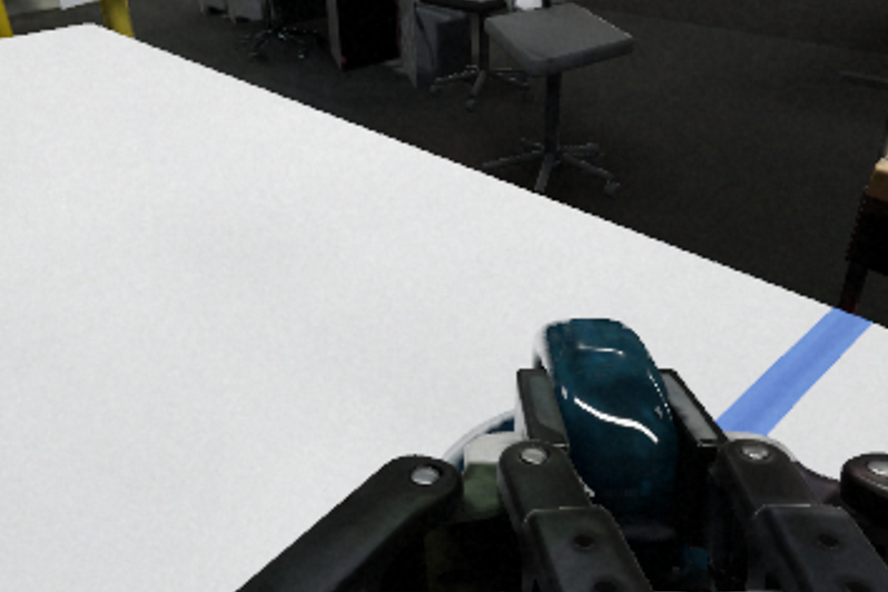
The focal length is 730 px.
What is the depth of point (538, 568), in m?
0.094
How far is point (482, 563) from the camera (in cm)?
11.8
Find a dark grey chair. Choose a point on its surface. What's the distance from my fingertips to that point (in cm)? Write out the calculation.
Where the fingertips would meet: pixel (593, 410), depth ≈ 17.0 cm
Dark grey chair: pixel (543, 43), depth ≈ 202.5 cm
Ahead = object depth - fingertip depth = 202.5 - 17.0 = 185.5 cm
Right of the fingertips ≈ 22.1 cm
Down from the fingertips ≈ -61.0 cm
Total distance = √(ahead² + right² + down²) = √(185.5² + 22.1² + (-61.0)²) = 196.5 cm
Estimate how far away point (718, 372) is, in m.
0.407
